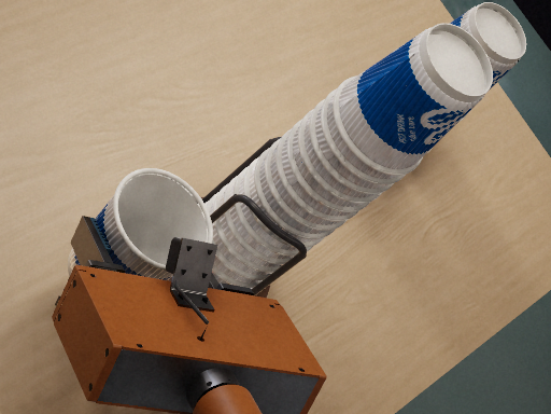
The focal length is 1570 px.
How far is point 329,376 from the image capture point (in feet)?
4.221

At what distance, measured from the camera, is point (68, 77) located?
1.276 meters

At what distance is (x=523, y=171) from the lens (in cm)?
155.0

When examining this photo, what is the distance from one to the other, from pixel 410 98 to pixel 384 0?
0.530 metres

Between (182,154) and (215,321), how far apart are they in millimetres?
310

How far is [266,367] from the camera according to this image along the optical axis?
3.282ft

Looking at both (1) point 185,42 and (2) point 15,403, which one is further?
(1) point 185,42

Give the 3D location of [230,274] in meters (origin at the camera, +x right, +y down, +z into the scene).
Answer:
(-0.034, 0.052, 1.212)

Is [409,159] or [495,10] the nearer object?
[409,159]

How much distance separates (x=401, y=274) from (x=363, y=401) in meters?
0.143

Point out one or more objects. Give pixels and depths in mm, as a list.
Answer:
- cup holder [257, 291]: 1211 mm

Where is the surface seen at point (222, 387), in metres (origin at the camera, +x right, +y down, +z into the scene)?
(-0.033, 0.111, 0.963)

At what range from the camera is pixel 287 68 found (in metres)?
1.427

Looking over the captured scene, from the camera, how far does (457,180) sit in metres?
1.488

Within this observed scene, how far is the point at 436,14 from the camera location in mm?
1587

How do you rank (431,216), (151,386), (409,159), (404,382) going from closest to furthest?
(151,386)
(409,159)
(404,382)
(431,216)

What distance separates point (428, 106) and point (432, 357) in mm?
383

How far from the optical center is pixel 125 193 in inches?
43.72
